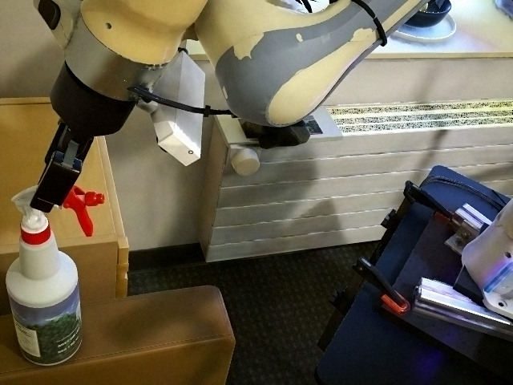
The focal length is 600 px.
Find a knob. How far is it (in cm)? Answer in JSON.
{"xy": [240, 160], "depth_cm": 138.5}
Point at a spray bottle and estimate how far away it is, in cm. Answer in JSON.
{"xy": [49, 277], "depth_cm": 72.3}
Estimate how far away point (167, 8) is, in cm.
45.9
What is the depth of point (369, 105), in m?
1.626
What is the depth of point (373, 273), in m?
0.945
